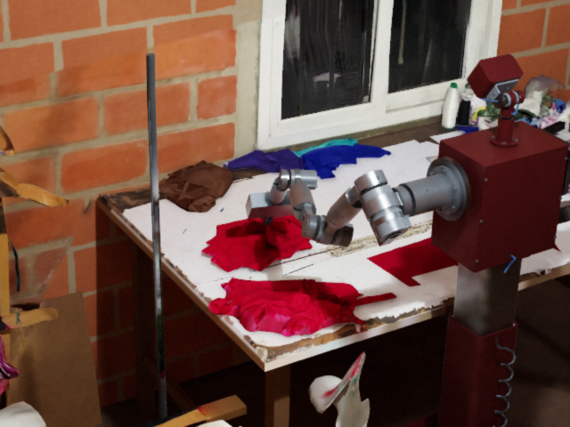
Input: Which one's further back, the purple fabric at column 254, row 159 or pixel column 341, row 283?
[a] pixel column 341, row 283 [b] the purple fabric at column 254, row 159
Output: [b] the purple fabric at column 254, row 159
Input: how much further is the blue fabric at column 347, row 154 than the large red fabric sheet at column 405, row 265 from the cam
[a] 0.5 feet [b] 1.0 feet [c] 2.0 feet
Output: [c] 2.0 feet
Input: Which object lies further away from the lens, pixel column 484, row 209 or the brown fabric at column 196, row 189?
[a] the brown fabric at column 196, row 189 [b] pixel column 484, row 209
Output: [a] the brown fabric at column 196, row 189
Input: What's the camera depth reading for pixel column 451, row 123?
[a] 28.8 feet [b] 14.6 feet
Output: [b] 14.6 feet
Input: What is the depth value of pixel column 305, row 247?
[a] 5.4 feet [b] 11.7 feet [c] 2.5 feet [d] 1.1 feet
Output: [b] 11.7 feet
